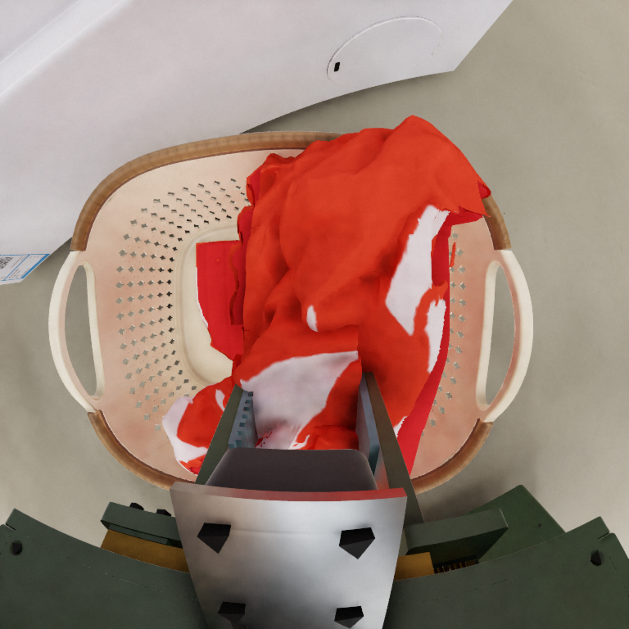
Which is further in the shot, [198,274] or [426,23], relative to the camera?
[198,274]

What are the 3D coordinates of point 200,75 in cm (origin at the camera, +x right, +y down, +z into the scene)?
(-7.4, -15.6, 15.3)

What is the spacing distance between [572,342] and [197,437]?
0.457m

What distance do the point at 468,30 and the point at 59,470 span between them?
786mm

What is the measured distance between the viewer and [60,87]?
94mm

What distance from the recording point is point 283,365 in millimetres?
112

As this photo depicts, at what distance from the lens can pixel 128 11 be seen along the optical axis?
7.6 cm

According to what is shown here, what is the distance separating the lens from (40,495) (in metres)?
0.369

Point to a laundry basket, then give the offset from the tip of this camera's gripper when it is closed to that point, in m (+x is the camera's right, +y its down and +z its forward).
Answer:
(141,453), offset (-0.129, 0.073, 0.062)

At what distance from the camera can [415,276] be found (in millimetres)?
104

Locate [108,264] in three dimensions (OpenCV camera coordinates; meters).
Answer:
(-0.155, -0.038, 0.199)

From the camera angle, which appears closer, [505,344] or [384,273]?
[384,273]

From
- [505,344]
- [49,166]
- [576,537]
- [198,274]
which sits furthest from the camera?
[505,344]

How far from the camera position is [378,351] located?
0.120m

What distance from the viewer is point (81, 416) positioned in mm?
341

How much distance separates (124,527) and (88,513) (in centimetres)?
56.0

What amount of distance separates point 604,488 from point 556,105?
2.342ft

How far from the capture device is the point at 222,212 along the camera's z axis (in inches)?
10.83
